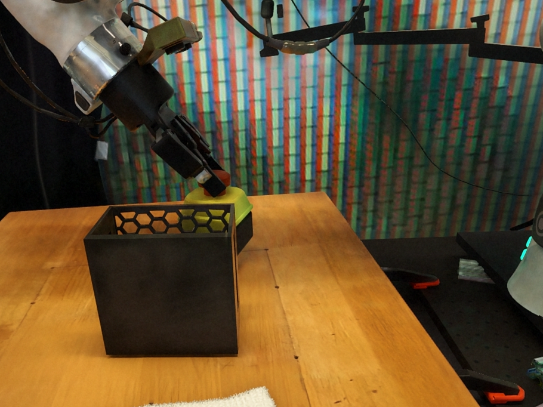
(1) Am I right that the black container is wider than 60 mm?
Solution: yes
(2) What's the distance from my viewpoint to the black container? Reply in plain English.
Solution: 418 mm or so.
